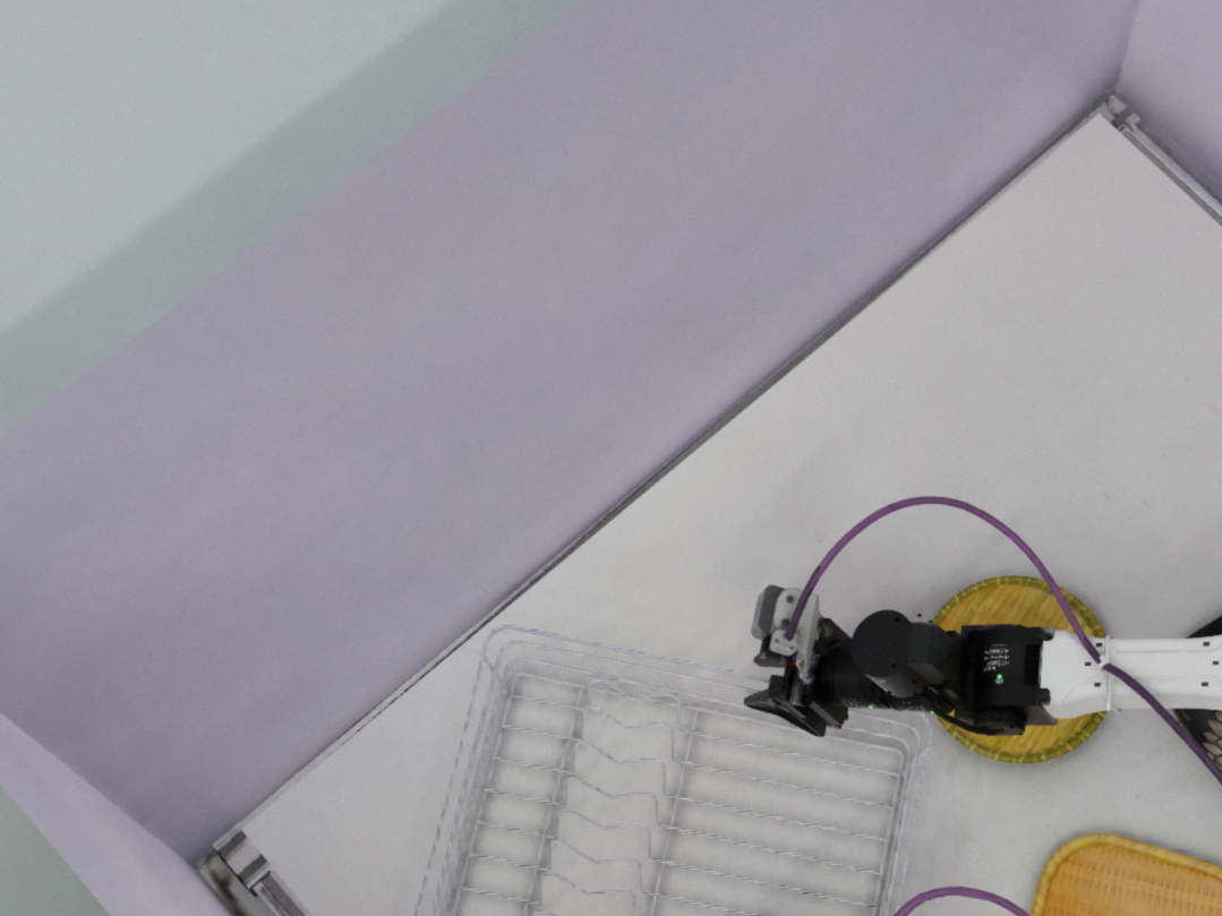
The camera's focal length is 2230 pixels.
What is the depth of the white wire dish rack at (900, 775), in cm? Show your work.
Physical size ~ 41.0 cm
Opposite edges: (454, 769), (907, 863)
Size in pixels = sqrt((907 - 454)**2 + (863 - 769)**2) = 463 px
Distance from the camera = focal length * physical size / size in pixels = 2230 * 41.0 / 463 = 197.5 cm
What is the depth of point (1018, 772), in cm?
205.3
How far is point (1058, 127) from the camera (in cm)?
231.9
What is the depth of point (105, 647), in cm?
157.4
